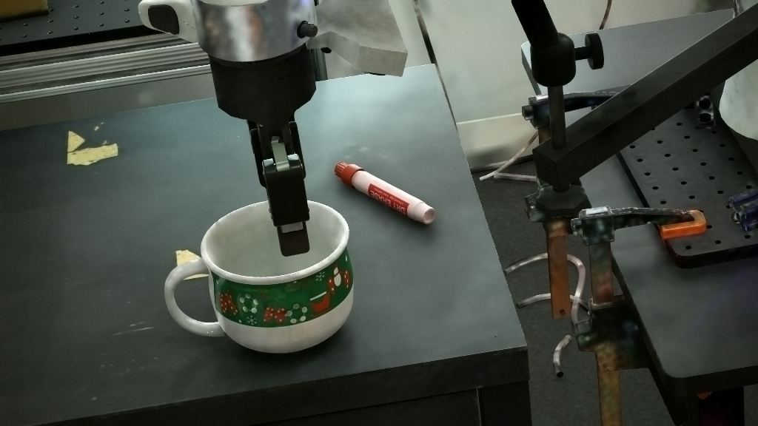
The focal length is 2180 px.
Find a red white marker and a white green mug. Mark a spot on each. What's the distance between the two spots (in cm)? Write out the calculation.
Red white marker: at (383, 195), depth ≈ 192.9 cm
White green mug: at (254, 303), depth ≈ 171.1 cm
Offset across the image ≈ 13.3 cm
Depth offset = 192.9 - 171.1 = 21.8 cm
Straight-line distance = sqrt(offset across the image^2 + depth offset^2) = sqrt(13.3^2 + 21.8^2) = 25.5 cm
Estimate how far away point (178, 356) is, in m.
1.77
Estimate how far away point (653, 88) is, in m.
1.23
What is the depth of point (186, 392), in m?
1.73
